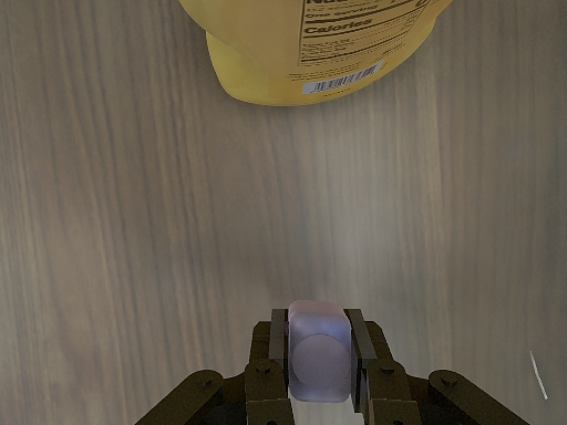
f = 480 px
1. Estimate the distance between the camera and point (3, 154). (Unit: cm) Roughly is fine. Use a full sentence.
Point (3, 154) lies at roughly 23 centimeters from the camera.
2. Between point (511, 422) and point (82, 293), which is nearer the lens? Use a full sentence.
Looking at point (82, 293) and point (511, 422), the camera sits closer to point (511, 422).
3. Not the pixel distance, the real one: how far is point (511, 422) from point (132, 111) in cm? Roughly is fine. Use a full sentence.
From point (511, 422) to point (132, 111) it is 20 centimeters.
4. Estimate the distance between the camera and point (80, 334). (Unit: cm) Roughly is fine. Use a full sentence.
The distance between the camera and point (80, 334) comes out to 24 centimeters.
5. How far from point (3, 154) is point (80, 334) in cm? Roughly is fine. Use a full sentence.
The 3D distance between point (80, 334) and point (3, 154) comes to 10 centimeters.
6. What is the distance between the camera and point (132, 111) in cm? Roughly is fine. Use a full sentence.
Point (132, 111) lies at roughly 23 centimeters from the camera.
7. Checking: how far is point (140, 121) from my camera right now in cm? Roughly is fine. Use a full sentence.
From the viewpoint of this photo, point (140, 121) is 23 centimeters away.
